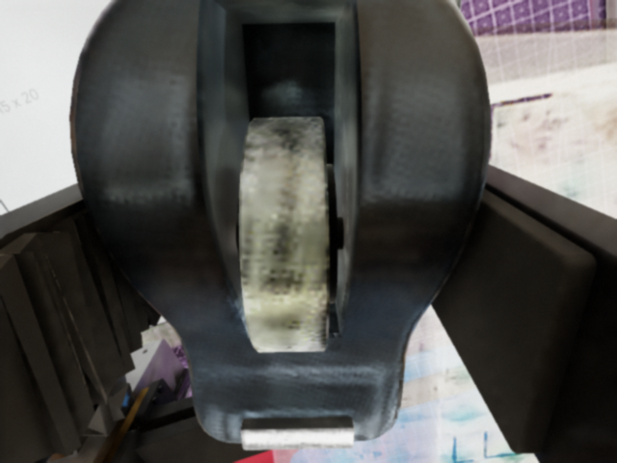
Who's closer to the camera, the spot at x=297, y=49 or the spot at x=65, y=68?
the spot at x=297, y=49
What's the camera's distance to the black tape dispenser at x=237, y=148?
about 0.067 metres
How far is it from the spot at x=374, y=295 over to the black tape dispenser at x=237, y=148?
about 0.036 metres
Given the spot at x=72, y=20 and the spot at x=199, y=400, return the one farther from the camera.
the spot at x=72, y=20
